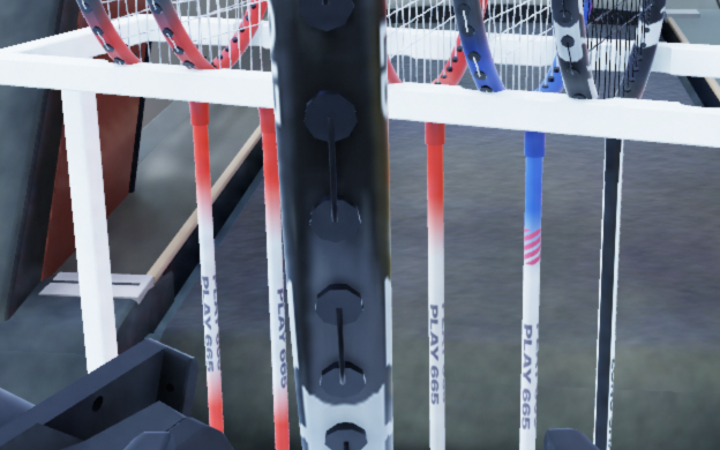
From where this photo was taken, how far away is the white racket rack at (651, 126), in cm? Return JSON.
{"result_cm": 41.9}

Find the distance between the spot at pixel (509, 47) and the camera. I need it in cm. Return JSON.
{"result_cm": 55.5}

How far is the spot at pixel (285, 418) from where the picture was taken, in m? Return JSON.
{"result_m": 0.600}

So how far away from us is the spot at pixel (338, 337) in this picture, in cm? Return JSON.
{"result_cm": 12.1}

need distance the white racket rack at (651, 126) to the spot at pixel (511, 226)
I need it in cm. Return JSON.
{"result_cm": 84.4}

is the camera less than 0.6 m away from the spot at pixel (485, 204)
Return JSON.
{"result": false}

